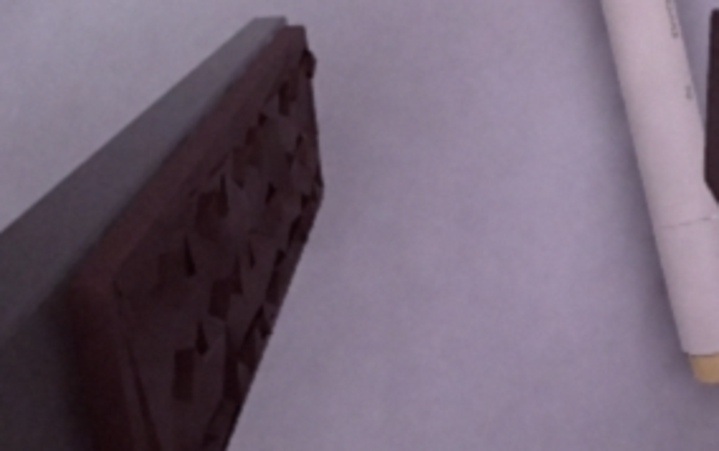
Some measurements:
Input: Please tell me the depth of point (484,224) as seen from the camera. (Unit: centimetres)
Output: 16.7
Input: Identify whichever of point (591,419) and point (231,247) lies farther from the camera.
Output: point (591,419)
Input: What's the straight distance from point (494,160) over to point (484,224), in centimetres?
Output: 1.2
